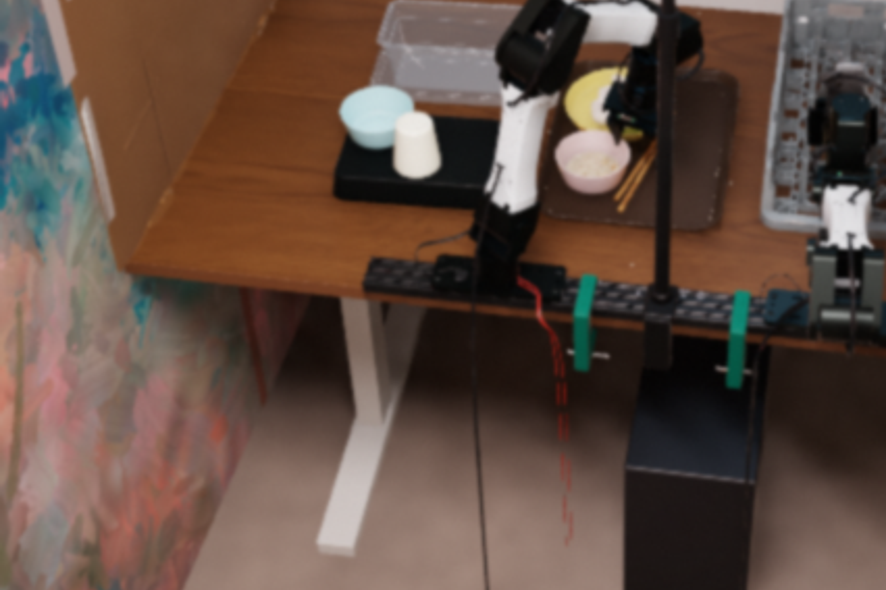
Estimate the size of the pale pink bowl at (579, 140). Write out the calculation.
Physical size ≈ 11.3 cm
Edges: (557, 162), (627, 162)
Size in the image = 627 − 557 = 70 px
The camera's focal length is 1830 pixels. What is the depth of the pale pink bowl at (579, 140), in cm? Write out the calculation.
Distance = focal length × physical size ÷ size in the image = 1830 × 11.3 ÷ 70 = 295.4 cm
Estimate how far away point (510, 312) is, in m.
2.770
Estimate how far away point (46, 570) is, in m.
2.720
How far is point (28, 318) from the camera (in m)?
2.550
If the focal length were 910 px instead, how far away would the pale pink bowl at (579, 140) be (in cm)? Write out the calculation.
Distance = focal length × physical size ÷ size in the image = 910 × 11.3 ÷ 70 = 146.9 cm
